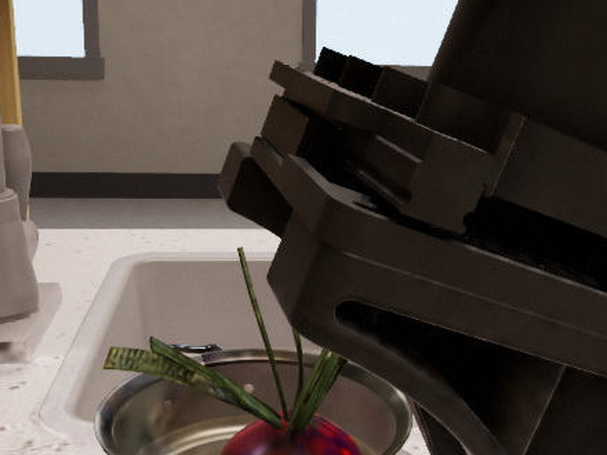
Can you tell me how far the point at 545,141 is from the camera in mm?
108

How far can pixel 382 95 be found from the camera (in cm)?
12.5

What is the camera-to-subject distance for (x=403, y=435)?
260 millimetres

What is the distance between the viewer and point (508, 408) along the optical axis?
4.67 inches

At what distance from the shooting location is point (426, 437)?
18.2cm

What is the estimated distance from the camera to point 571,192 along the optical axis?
0.11 m

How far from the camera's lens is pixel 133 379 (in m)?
0.29

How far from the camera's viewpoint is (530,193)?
4.30 inches

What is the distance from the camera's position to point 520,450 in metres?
0.12
